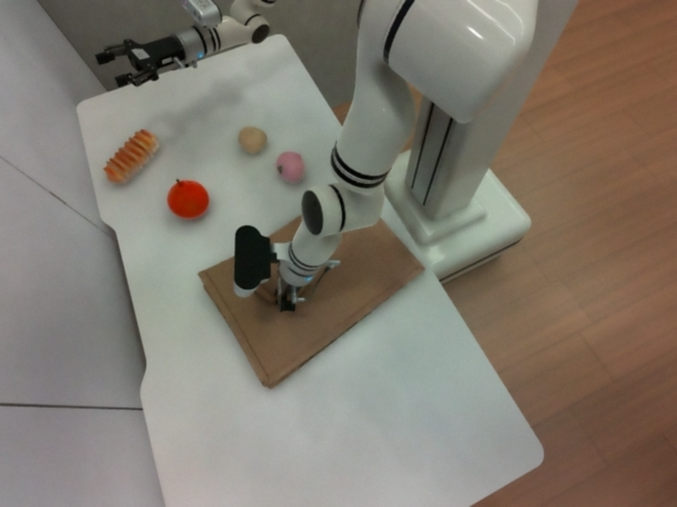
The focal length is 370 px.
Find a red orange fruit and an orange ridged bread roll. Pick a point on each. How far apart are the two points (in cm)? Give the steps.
Red orange fruit: at (189, 193), depth ≈ 76.3 cm
Orange ridged bread roll: at (134, 152), depth ≈ 85.9 cm
Gap across the image ≈ 20.2 cm
Depth gap = 85.9 - 76.3 = 9.6 cm
Total distance = √(gap across the image² + depth gap²) = √(20.2² + 9.6²) = 22.4 cm
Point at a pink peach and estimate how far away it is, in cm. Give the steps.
Pixel: (284, 165)
Edges: (290, 151), (290, 182)
Apparent size = 182 - 151 = 31 px
Actual size ≈ 6.7 cm
Depth = focal length · actual size / apparent size = 370 · 6.7 / 31 = 80.0 cm
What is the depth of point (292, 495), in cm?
59.6
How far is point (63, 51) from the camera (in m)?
1.085
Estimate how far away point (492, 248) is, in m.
1.268
